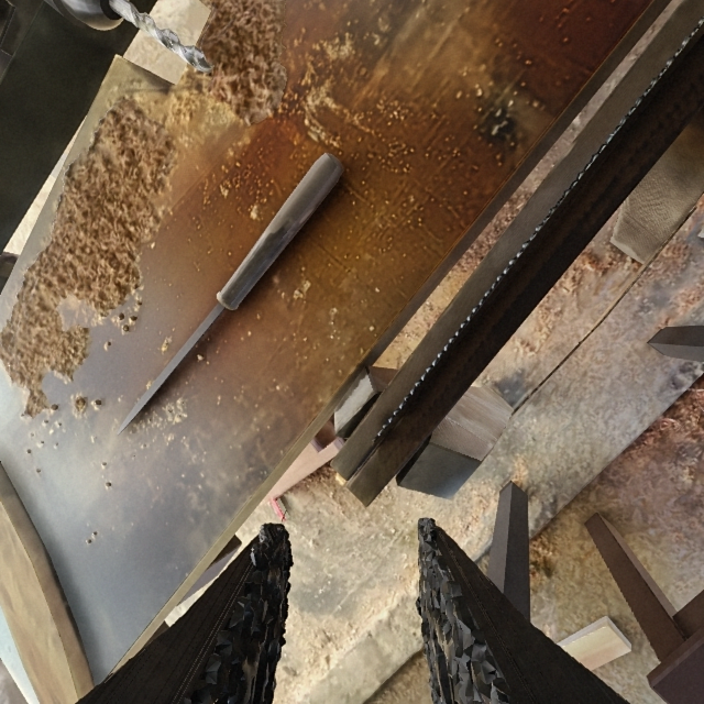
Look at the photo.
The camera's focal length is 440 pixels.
> Can you tell me which is farther away, the file at pixel (320, 184) or the saw at pixel (636, 109)?
the file
> I need to know if point (242, 591) is closer than 1 inch to the camera. (yes/no)
no
> What's the z-distance of the dark brown wooden furniture at pixel (683, 635) from the camera?
20.0 inches
> How far off is point (255, 554) from whoever took this picture?
2.8 inches
